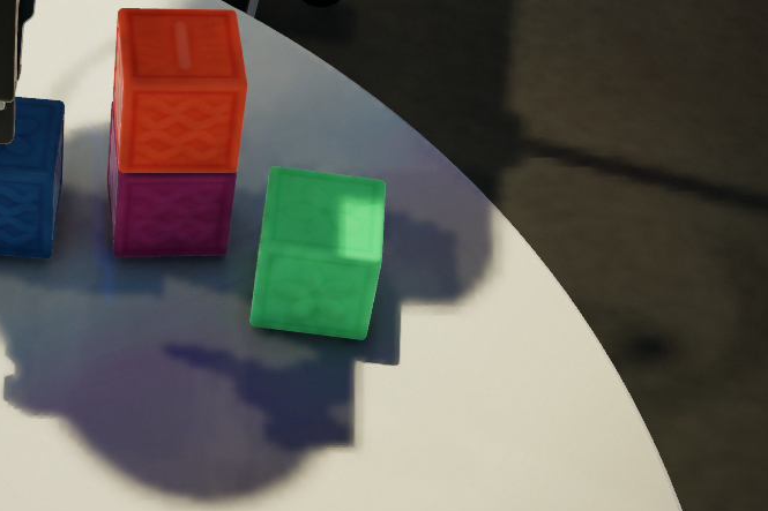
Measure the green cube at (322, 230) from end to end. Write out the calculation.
Actual span ≈ 7.4 cm
Edge pixels: (310, 333), (330, 173)
Span in pixels = sqrt((330 - 310)^2 + (333 - 173)^2) = 161 px
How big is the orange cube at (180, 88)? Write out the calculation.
Actual span ≈ 7.4 cm
Edge pixels: (180, 9), (180, 172)
Span in pixels = 172 - 9 = 163 px
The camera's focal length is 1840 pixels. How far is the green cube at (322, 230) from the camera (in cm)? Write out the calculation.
Depth = focal length * actual span / span in pixels = 1840 * 7.4 / 161 = 84.6 cm
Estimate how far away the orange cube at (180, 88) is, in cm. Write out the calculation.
Depth = focal length * actual span / span in pixels = 1840 * 7.4 / 163 = 83.5 cm
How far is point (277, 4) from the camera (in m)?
2.199
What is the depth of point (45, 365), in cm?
81.2
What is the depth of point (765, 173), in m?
2.089
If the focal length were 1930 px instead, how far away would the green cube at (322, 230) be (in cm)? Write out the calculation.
Depth = focal length * actual span / span in pixels = 1930 * 7.4 / 161 = 88.7 cm
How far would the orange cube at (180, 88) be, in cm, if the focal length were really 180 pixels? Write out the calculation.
Depth = focal length * actual span / span in pixels = 180 * 7.4 / 163 = 8.2 cm
